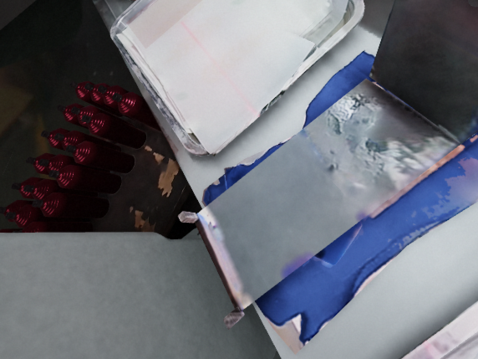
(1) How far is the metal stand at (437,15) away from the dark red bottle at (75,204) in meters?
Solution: Going straight from the metal stand at (437,15) to the dark red bottle at (75,204) covers 0.996 m.
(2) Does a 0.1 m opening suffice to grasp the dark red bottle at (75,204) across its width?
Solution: Yes.
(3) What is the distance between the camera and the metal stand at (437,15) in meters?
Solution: Measured from the camera, the metal stand at (437,15) is 0.127 m away.
